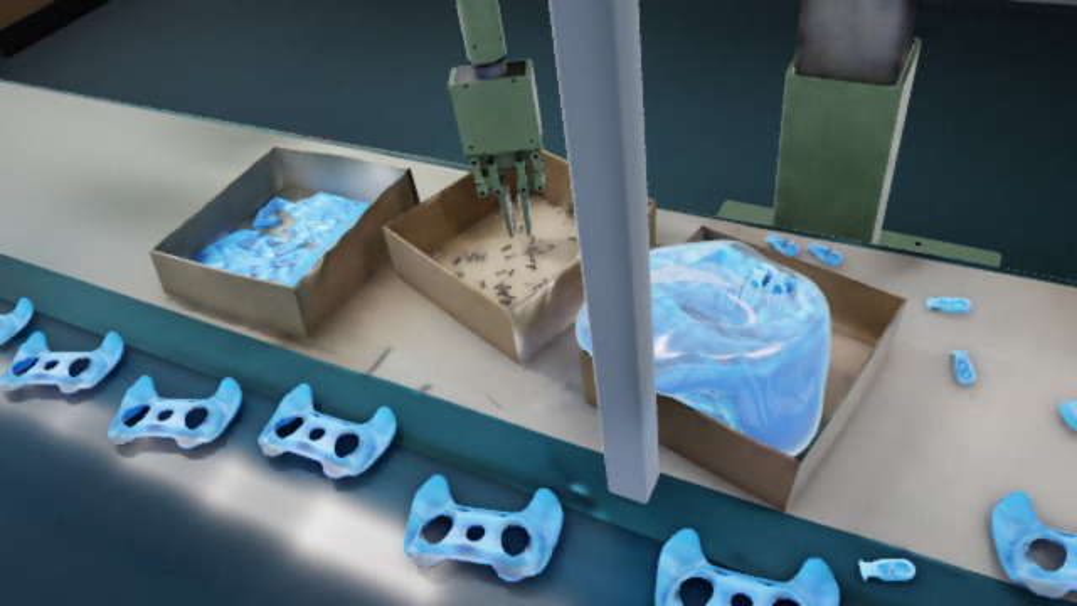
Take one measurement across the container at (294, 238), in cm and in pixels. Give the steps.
True size: about 29.7 cm
Opposite edges: (212, 308), (384, 163)
Size in pixels = sqrt((384 - 212)^2 + (308 - 163)^2) = 225 px
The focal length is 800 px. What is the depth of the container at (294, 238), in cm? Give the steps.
Distance = focal length * true size / size in pixels = 800 * 29.7 / 225 = 105.6 cm
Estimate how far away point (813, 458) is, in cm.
73.1
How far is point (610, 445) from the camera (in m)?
0.720
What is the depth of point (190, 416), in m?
0.921
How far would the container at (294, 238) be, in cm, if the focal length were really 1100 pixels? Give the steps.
Distance = focal length * true size / size in pixels = 1100 * 29.7 / 225 = 145.2 cm
